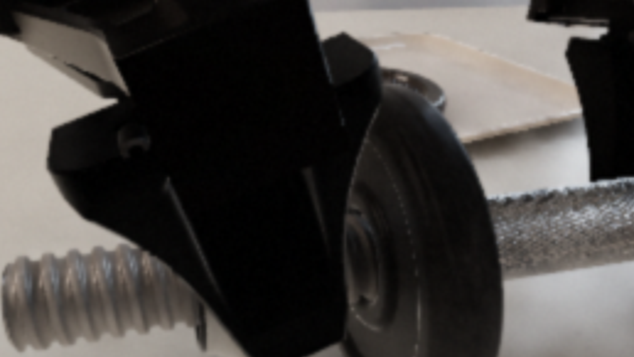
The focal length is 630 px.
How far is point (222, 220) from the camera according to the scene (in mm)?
121

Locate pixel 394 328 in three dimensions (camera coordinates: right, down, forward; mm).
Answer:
(20, 39, 166)

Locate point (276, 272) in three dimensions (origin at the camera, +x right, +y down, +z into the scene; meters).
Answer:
(-0.009, 0.019, 0.130)

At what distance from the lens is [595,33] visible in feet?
1.960

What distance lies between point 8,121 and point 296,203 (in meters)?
0.319

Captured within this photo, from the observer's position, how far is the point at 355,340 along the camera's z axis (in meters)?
0.196

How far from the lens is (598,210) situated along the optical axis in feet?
0.616

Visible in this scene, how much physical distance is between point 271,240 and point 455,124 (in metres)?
0.277

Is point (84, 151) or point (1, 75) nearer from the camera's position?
point (84, 151)

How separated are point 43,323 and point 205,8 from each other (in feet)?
0.372

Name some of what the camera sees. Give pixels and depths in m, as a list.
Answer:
- silver dumbbell bar (131, 291): 0.151 m

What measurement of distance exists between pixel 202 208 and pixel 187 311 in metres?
0.096

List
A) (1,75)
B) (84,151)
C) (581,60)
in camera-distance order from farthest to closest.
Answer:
(1,75), (581,60), (84,151)

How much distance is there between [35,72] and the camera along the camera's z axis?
0.465 meters

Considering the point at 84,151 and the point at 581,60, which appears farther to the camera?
the point at 581,60

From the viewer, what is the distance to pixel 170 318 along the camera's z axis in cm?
15.7

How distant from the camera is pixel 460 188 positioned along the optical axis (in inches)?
5.50

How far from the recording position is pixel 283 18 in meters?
0.061
